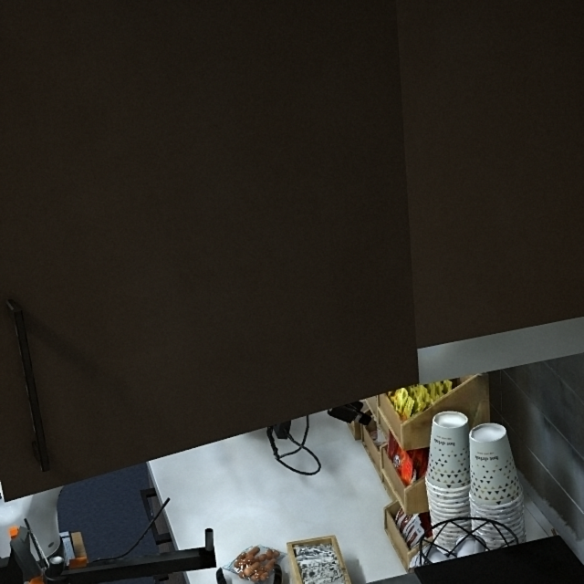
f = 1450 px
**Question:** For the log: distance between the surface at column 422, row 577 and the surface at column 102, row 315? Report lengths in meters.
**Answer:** 0.63 meters

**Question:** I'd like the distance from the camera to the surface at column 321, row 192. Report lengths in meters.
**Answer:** 1.81 meters

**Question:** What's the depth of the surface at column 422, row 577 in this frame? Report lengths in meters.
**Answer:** 2.04 meters

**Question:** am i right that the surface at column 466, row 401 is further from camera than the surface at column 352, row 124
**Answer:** Yes

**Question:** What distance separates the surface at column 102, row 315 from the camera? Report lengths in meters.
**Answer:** 1.74 meters

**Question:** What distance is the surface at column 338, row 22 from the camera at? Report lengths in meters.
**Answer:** 1.74 meters

